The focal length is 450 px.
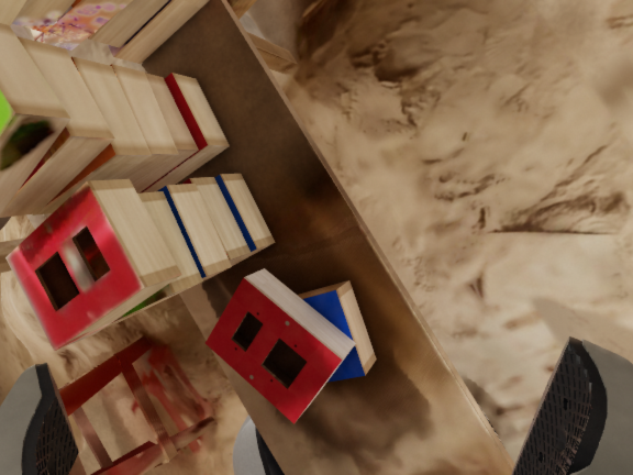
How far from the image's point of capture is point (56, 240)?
0.323m

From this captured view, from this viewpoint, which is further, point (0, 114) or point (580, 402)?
point (0, 114)

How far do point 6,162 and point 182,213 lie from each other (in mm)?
125

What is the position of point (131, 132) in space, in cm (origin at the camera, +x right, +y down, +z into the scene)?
(-14.9, -8.4, 36.2)

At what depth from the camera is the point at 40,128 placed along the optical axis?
28.9 cm

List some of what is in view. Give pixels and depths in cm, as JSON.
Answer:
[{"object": "blue wooden block", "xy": [350, 323], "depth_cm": 41.3}]

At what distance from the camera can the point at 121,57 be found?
47.4cm

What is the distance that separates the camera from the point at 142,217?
0.328 meters

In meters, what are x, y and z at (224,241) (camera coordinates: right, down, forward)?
(-0.083, 0.004, 0.410)

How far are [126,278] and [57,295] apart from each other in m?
0.098

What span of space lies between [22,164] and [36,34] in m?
0.167

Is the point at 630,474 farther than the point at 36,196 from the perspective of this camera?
No

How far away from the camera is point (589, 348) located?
0.091 meters

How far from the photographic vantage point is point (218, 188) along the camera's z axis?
0.438 meters

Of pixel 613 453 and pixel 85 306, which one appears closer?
pixel 613 453

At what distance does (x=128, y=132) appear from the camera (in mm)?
359

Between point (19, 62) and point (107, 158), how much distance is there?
81 millimetres

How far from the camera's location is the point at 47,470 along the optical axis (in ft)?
0.322
